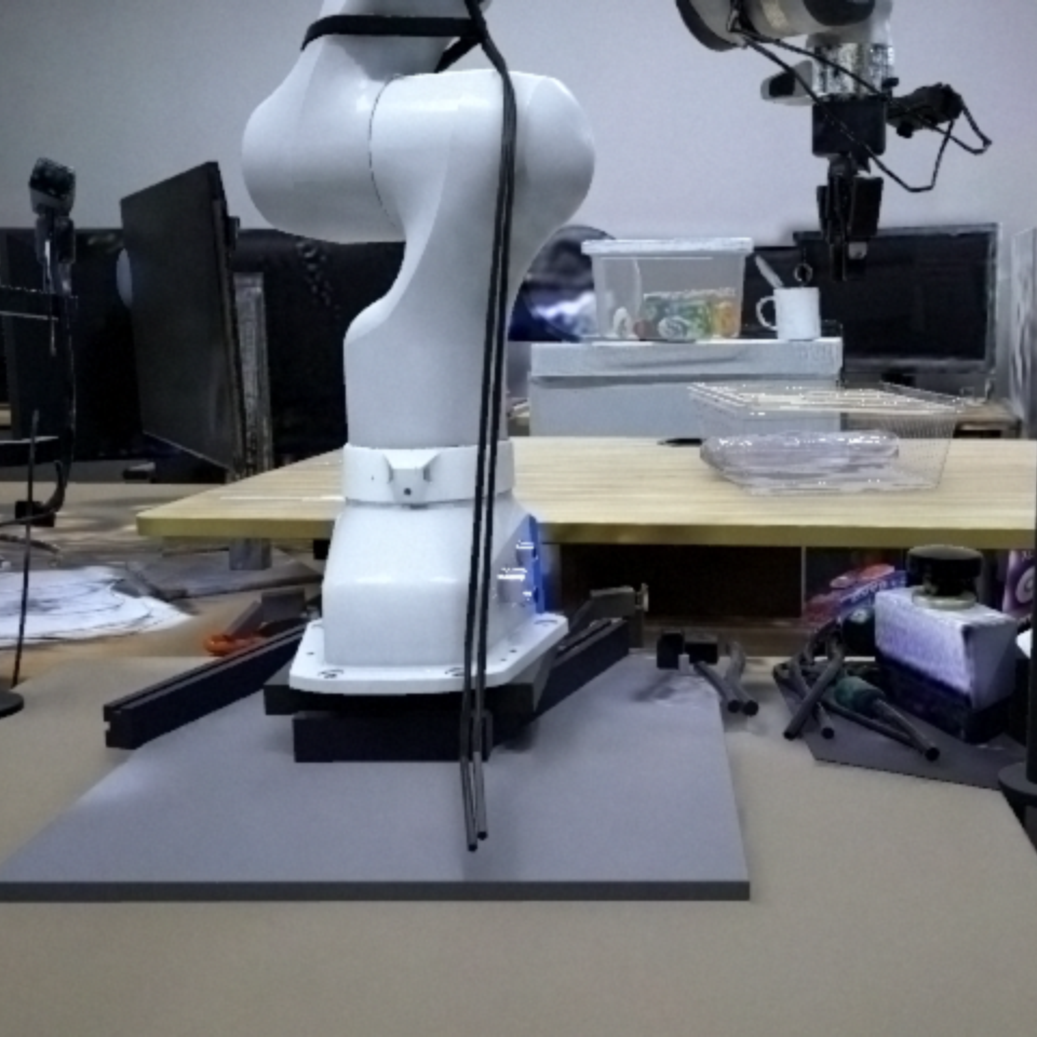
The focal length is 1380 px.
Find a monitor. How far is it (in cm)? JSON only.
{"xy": [217, 355], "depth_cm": 155.8}
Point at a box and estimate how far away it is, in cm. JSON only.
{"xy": [947, 679], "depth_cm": 91.7}
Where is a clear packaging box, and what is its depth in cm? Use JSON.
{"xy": [906, 448], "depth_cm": 136.6}
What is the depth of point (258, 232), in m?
2.110
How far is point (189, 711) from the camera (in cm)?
93.4
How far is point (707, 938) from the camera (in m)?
0.651
